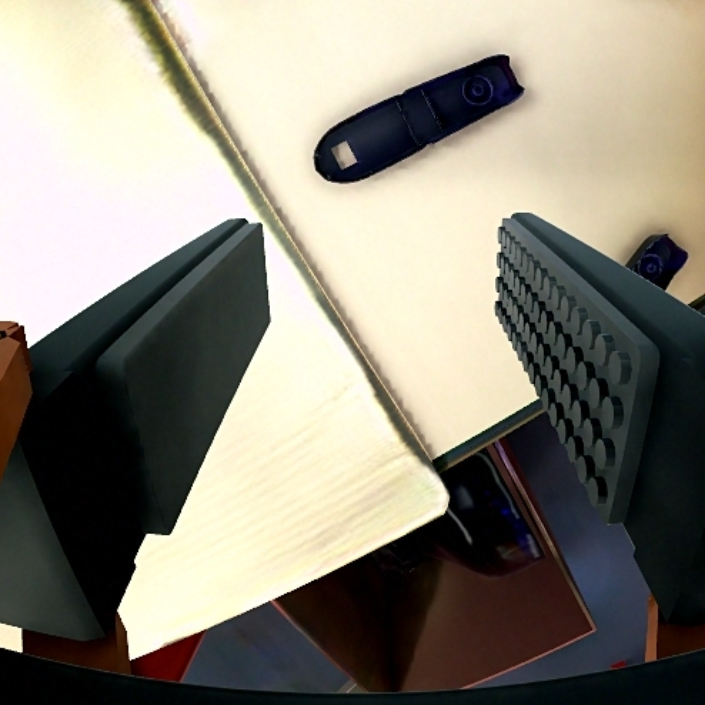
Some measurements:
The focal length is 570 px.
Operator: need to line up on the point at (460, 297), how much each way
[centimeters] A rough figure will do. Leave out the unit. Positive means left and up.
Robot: [-4, -6]
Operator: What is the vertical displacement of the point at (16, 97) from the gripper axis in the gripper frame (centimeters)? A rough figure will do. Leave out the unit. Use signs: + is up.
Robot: 6
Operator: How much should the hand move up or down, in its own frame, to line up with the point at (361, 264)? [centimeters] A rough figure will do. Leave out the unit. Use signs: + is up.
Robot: -4
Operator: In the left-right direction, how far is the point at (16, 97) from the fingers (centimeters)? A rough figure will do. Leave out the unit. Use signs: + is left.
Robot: 19
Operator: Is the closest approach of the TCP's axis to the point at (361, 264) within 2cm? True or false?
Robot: false
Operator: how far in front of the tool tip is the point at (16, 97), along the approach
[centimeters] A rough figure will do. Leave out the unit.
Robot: 15
